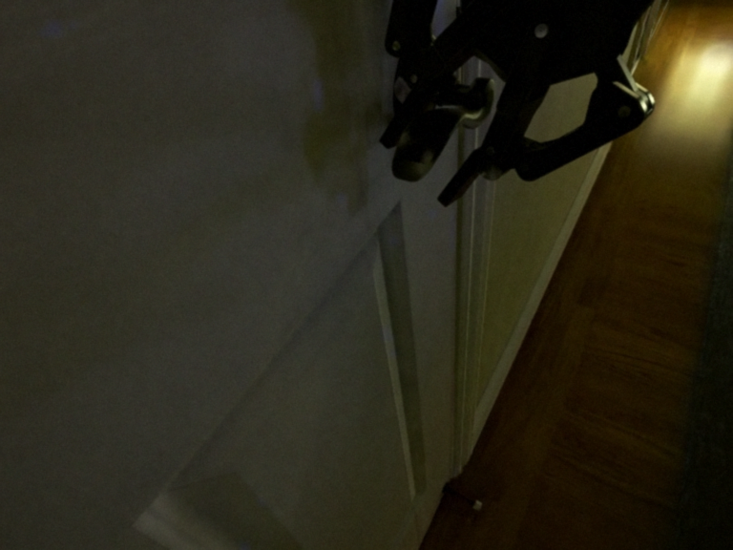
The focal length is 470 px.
Query: Do you think the spot at pixel (32,543) or the spot at pixel (416,126) is closer to the camera?
Result: the spot at pixel (32,543)
Query: Do you think the spot at pixel (450,427) or the spot at pixel (83,275) is closer to the camera?
Result: the spot at pixel (83,275)
Query: Do you think the spot at pixel (227,180) or the spot at pixel (396,364) is closer to the camera?
Result: the spot at pixel (227,180)
Query: Along the viewing direction, how far away is the spot at pixel (110,293)?
Result: 164 mm
Query: Estimate the distance that separates the spot at pixel (227,180) and the spot at pixel (416,126).
Result: 102 mm
